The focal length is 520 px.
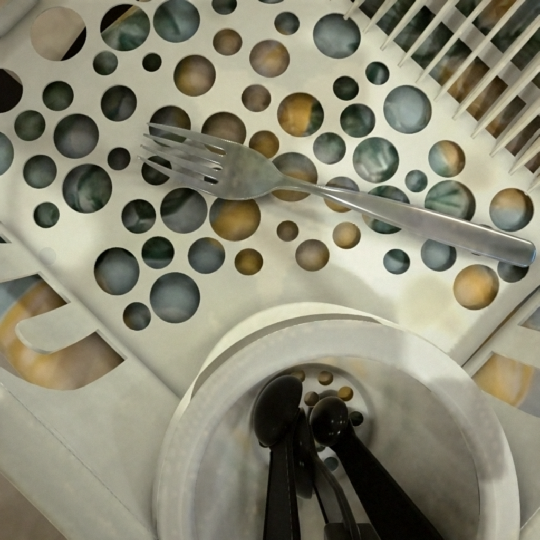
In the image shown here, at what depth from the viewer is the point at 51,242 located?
0.872 feet

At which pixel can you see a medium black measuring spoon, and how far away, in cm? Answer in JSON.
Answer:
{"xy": [287, 392], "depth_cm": 24.3}

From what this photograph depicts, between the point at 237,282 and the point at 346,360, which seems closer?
the point at 346,360

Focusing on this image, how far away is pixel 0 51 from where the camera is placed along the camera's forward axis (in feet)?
0.882

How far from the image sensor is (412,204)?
0.261 meters

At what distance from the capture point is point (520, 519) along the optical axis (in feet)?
0.575

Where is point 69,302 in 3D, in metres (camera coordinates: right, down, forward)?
(-0.098, 0.016, 0.256)

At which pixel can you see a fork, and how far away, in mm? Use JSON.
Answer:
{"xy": [252, 167], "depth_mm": 266}

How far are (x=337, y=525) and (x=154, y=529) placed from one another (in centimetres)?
6.2

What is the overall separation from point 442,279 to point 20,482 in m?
0.208

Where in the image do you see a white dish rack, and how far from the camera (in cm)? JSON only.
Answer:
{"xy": [157, 435], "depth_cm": 21.8}

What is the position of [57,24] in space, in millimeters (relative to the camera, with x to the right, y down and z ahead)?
(-417, -481, 1027)

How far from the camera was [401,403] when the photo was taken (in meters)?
0.223

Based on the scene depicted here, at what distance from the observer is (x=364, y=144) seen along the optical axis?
0.281 metres

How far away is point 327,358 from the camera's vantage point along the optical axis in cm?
22.1

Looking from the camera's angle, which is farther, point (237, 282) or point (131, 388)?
point (237, 282)

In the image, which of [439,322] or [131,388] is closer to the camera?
[131,388]

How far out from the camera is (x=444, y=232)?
0.263 meters

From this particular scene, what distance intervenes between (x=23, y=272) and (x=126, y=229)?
53 millimetres

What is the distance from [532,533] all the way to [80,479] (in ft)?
0.481
